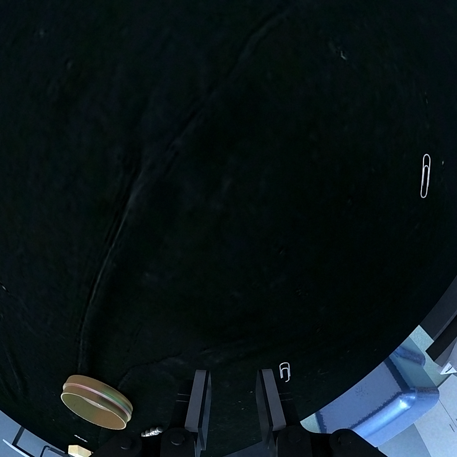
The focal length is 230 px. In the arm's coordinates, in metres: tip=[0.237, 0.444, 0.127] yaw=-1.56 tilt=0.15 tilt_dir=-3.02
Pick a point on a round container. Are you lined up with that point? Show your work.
Round container: pixel (77, 394)
Where the gripper would land: (231, 332)
Error right in the picture ~ -0.137 m
Error up in the picture ~ -0.078 m
Picture right, in the arm's axes = (cos(yaw), sin(yaw)) = (cos(-1.56), sin(-1.56)) = (0.011, -1.000)
Picture up, in the arm's axes = (-sin(yaw), cos(yaw)) = (1.000, 0.011)
Move = error right * picture right + error up * picture up = -0.137 * (0.011, -1.000) + (-0.078) * (1.000, 0.011) = (-0.080, 0.136) m
New position = tip + move = (0.237, 0.444) + (-0.080, 0.136) = (0.157, 0.580) m
Distance to move = sqrt((-0.080)**2 + 0.136**2) = 0.158 m
Lined up (within 0.02 m)? 0.158 >= 0.02, so no
